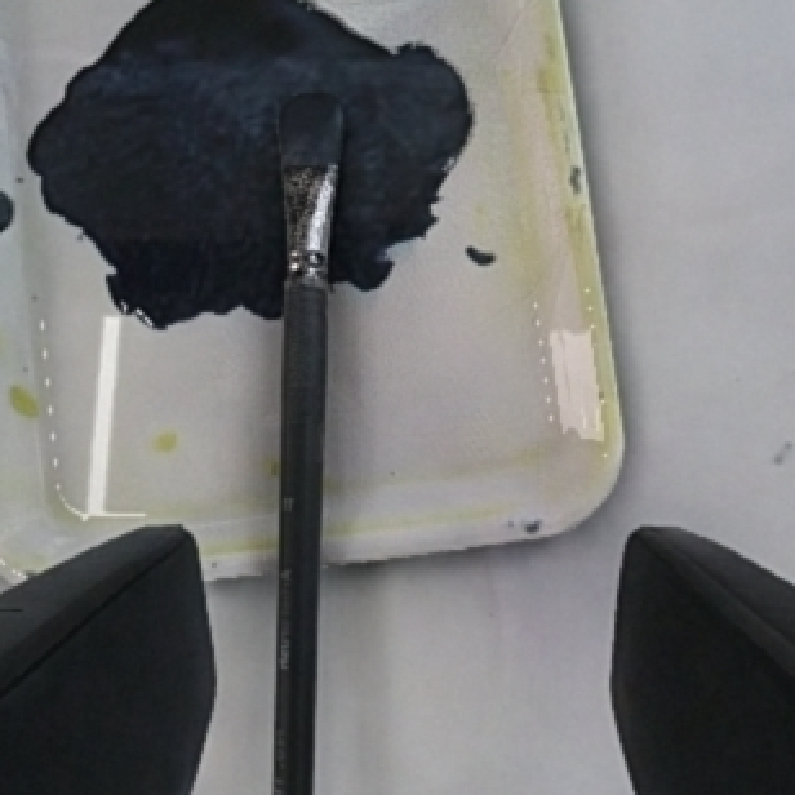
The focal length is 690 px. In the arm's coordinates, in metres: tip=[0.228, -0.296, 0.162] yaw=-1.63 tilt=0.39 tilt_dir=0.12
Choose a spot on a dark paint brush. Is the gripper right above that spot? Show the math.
Dark paint brush: pixel (308, 150)
Spot straight below the gripper: (453, 521)
Error right in the image ~ -0.045 m
Error up in the image ~ 0.112 m
Image right, in the arm's axes = (cos(yaw), sin(yaw)) = (cos(-1.63), sin(-1.63)) = (-0.059, -0.998)
Image up, in the arm's axes = (-sin(yaw), cos(yaw)) = (0.998, -0.059)
Move = error right * image right + error up * image up = -0.045 * (-0.059, -0.998) + 0.112 * (0.998, -0.059) = (0.114, 0.038) m
Target = tip + move = (0.228, -0.296) + (0.114, 0.038) = (0.342, -0.258) m
Distance to move = sqrt(0.114**2 + 0.038**2) = 0.120 m
Lined up (within 0.02 m)? 0.120 >= 0.02, so no
